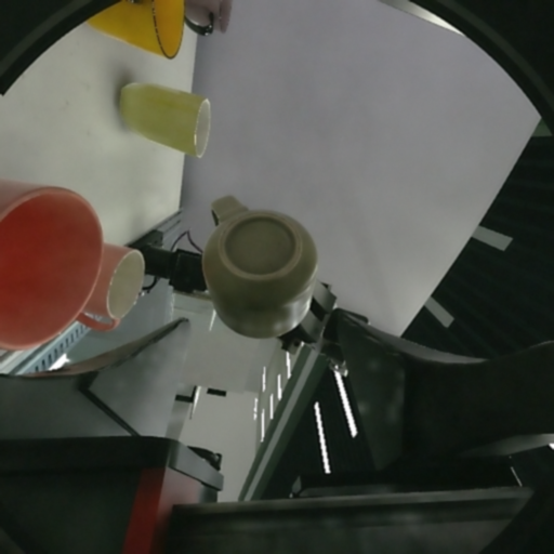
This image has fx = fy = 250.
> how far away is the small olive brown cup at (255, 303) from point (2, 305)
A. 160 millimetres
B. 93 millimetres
A.
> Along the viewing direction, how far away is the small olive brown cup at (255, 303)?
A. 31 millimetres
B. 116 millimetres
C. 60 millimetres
B.
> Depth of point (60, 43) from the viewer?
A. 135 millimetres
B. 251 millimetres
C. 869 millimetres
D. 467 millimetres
B.
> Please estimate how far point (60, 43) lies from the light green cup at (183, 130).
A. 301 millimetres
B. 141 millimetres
B.
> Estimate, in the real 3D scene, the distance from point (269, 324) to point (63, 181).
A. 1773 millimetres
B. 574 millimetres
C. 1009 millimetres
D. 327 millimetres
D.
